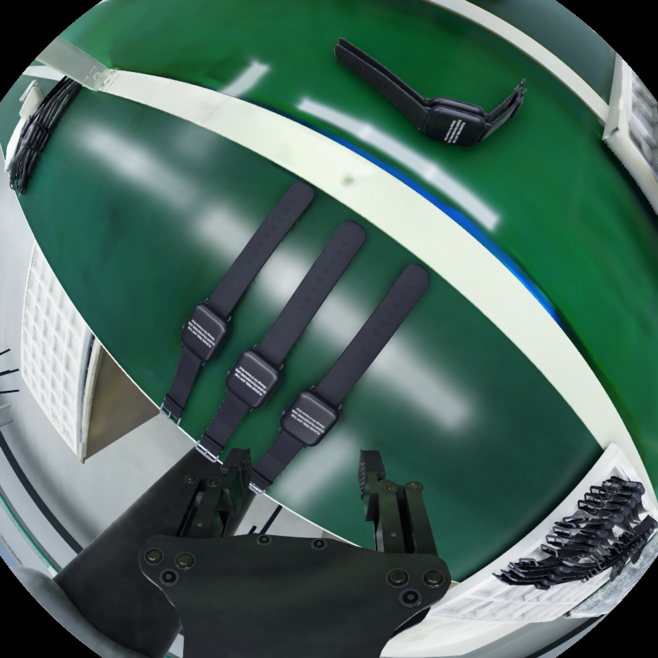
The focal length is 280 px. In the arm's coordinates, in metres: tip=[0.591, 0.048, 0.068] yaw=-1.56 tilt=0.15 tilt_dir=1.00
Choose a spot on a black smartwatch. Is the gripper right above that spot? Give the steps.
Black smartwatch: at (453, 128)
Spot straight below the gripper: (326, 400)
Error right in the picture ≈ 0.093 m
Error up in the picture ≈ 0.202 m
Picture right, in the arm's axes = (cos(yaw), sin(yaw)) = (cos(-1.56), sin(-1.56)) = (0.011, -1.000)
Picture up, in the arm's axes = (-sin(yaw), cos(yaw)) = (1.000, 0.011)
Move = error right * picture right + error up * picture up = 0.093 * (0.011, -1.000) + 0.202 * (1.000, 0.011) = (0.203, -0.091) m
New position = tip + move = (0.591, 0.048) + (0.203, -0.091) = (0.794, -0.043) m
Length of the move = sqrt(0.203^2 + (-0.091)^2) = 0.222 m
Lined up (within 0.02 m)? 0.222 >= 0.02, so no
